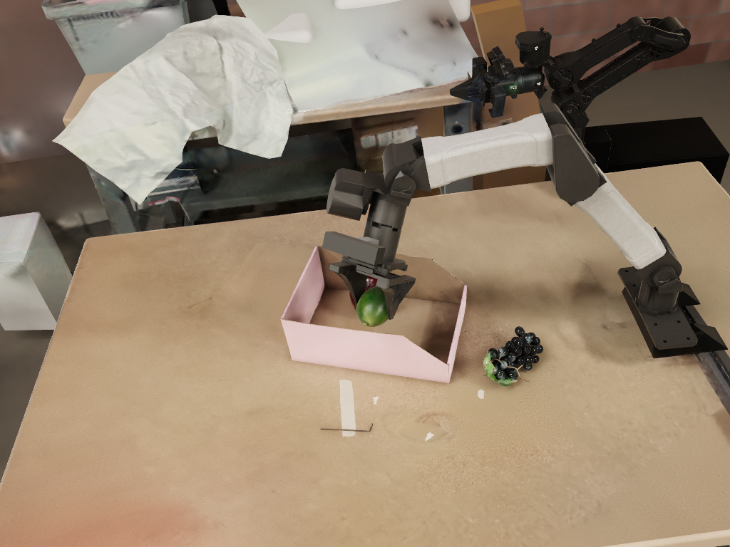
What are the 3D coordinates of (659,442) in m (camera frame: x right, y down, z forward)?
(0.480, 0.276, 1.110)

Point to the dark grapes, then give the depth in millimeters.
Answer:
(500,359), 1220 millimeters

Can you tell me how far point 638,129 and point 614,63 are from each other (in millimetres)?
358

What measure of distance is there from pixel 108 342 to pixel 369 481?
0.64 meters

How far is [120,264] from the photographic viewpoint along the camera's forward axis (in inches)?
62.07

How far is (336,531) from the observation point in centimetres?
104.7

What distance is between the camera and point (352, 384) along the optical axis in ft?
4.12

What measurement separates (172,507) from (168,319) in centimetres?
44.2

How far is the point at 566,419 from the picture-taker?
3.800 feet

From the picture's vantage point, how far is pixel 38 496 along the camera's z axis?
1141mm

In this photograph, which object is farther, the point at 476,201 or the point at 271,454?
the point at 476,201

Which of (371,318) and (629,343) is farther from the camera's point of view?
(629,343)

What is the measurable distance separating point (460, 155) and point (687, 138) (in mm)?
1112

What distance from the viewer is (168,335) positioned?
1393 millimetres

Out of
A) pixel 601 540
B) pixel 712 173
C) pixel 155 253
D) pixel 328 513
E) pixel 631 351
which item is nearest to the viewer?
pixel 601 540

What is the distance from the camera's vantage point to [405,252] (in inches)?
59.75

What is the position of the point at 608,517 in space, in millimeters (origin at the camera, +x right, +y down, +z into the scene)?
(367, 368, 1025)

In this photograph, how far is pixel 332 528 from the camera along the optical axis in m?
1.05
